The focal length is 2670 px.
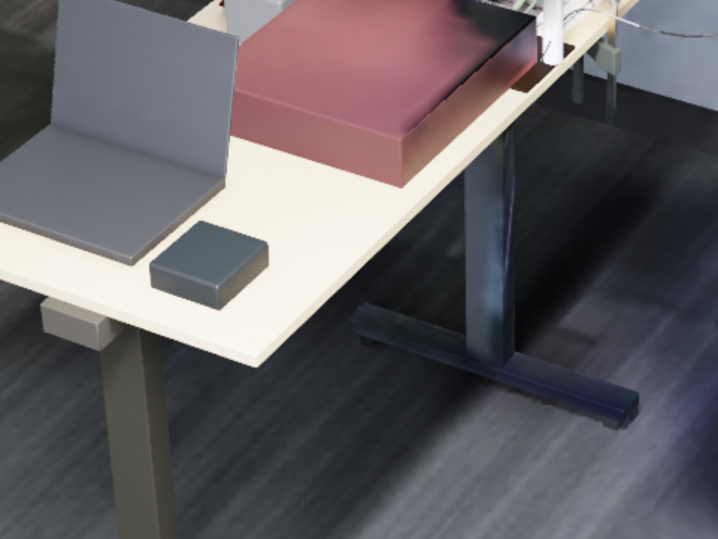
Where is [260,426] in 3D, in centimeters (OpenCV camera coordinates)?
(-18.5, 29.4, 501.6)

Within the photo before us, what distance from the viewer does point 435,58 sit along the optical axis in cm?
407.9

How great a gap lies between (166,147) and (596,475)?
4.132ft

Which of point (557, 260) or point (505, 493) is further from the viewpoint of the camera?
point (557, 260)

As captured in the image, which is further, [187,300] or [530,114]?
[530,114]

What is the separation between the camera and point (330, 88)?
4.015 metres

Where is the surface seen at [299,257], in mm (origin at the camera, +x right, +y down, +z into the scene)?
(-85, -17, 3809)

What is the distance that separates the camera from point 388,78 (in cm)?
403.6

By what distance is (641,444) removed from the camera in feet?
16.166

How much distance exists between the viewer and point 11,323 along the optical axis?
5308 mm

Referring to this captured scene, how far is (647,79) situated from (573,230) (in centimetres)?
42.9

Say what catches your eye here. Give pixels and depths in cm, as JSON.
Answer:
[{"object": "laptop", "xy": [106, 126], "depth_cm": 403.8}]

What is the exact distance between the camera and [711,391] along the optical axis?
504.3cm

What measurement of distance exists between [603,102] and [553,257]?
513 mm

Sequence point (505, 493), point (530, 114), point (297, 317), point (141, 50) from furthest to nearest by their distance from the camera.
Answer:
point (530, 114) → point (505, 493) → point (141, 50) → point (297, 317)

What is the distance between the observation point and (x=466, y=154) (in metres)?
4.021

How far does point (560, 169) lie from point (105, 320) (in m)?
2.099

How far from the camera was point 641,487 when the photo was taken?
4829 millimetres
